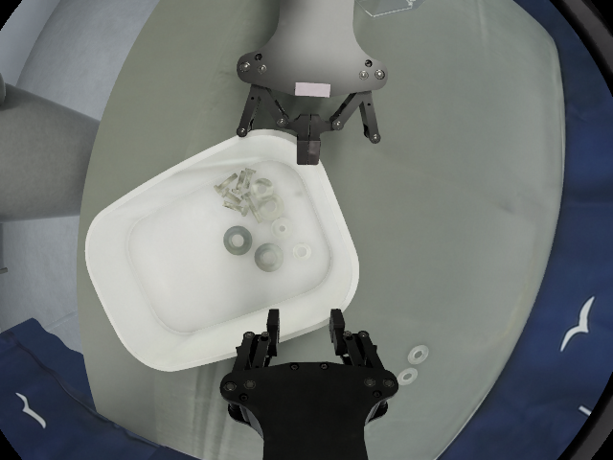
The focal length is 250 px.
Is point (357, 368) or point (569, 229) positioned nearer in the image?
point (357, 368)

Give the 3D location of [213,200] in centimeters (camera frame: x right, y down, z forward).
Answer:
(-9.3, -2.9, 23.8)

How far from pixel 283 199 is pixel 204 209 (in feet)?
0.263

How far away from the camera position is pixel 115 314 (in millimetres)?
187

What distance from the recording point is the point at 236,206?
0.762 ft

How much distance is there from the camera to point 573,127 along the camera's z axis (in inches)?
8.76

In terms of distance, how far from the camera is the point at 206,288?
246mm

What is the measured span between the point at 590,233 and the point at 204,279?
520 mm

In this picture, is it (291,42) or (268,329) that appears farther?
(268,329)

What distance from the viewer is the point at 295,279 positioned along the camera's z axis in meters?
0.249

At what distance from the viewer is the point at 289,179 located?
24.0 cm

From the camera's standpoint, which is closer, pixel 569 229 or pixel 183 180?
pixel 183 180

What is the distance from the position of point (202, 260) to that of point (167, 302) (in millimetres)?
70

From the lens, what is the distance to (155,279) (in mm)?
242

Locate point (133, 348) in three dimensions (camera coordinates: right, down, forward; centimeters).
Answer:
(-17.0, 11.6, 18.7)

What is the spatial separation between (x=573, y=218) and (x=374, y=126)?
381 millimetres

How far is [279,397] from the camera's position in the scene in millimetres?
100
